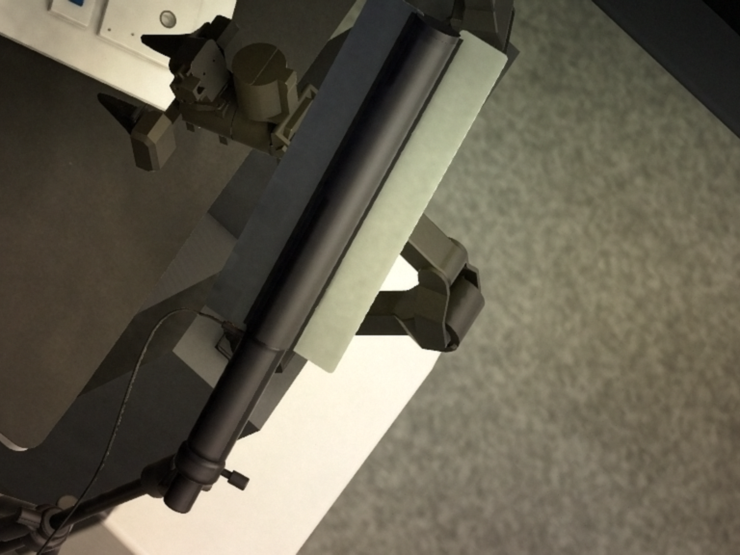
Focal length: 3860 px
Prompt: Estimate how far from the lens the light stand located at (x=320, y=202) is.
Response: ~3.70 meters

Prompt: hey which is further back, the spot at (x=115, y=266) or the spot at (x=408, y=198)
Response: the spot at (x=115, y=266)

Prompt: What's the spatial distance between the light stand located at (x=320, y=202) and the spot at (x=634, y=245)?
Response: ~2.23 meters

